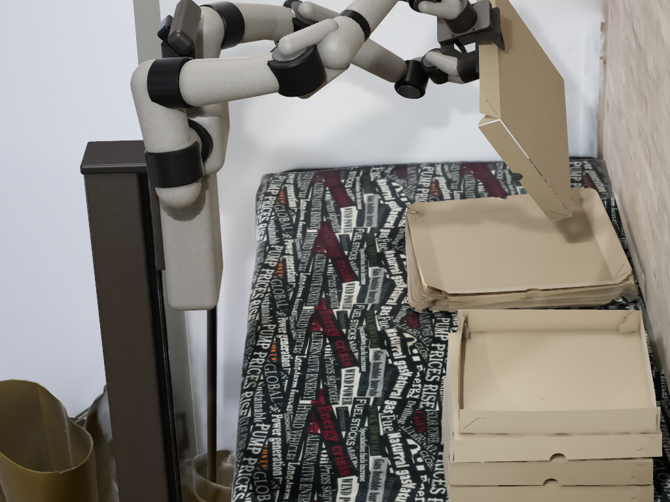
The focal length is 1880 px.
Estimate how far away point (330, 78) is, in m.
3.14
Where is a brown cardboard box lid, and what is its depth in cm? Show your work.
Location: (542, 132)
Endpoints: (515, 9), (526, 190)
Size in the image = sqrt((526 - 515)^2 + (190 - 9)^2) = 181 px
Real size: about 35.9 cm
Depth = focal length * real size / size in the image = 1880 * 35.9 / 181 = 372.9 cm
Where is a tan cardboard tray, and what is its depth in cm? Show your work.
Location: (566, 259)
Endpoints: (416, 252), (616, 233)
Size in the image = sqrt((616 - 416)^2 + (252 - 233)^2) = 201 px
Real size: about 41.0 cm
Depth = focal length * real size / size in the image = 1880 * 41.0 / 201 = 383.5 cm
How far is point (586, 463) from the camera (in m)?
3.05
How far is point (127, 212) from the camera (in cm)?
340.9
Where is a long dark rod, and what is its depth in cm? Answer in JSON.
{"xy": [207, 482], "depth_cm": 446.7}
